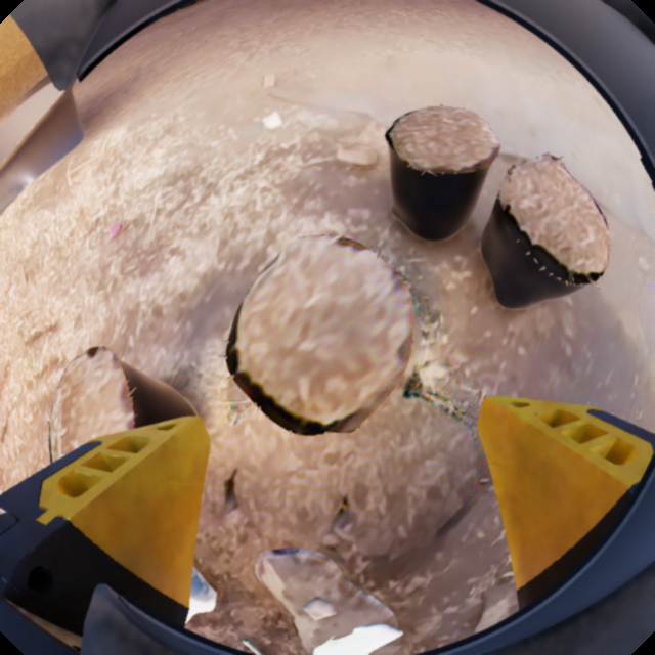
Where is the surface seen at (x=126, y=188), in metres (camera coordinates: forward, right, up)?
(0.322, -0.270, 0.186)

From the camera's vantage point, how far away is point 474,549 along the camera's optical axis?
0.197m

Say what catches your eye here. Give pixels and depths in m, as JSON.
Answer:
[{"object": "short black cylinder", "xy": [326, 338], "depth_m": 0.143}, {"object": "small tan chunk", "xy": [367, 156], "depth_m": 0.314}]

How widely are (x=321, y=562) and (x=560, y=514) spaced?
0.680 feet

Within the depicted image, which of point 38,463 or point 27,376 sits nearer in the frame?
point 38,463

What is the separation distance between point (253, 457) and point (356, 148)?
34.0 centimetres

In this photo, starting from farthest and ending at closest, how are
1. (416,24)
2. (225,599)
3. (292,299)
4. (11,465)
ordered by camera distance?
(416,24)
(11,465)
(225,599)
(292,299)

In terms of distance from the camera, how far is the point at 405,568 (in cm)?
19.3

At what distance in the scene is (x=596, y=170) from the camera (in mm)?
282

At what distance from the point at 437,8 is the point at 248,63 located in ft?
2.580

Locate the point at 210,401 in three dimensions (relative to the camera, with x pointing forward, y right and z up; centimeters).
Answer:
(24.6, -10.1, -6.4)

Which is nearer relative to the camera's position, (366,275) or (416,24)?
(366,275)

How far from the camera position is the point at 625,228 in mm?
260

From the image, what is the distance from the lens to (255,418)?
0.241 meters

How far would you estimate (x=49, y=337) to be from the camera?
274mm

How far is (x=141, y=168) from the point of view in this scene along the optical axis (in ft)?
1.075

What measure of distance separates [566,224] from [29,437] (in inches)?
22.71

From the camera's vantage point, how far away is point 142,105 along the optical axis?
391 mm
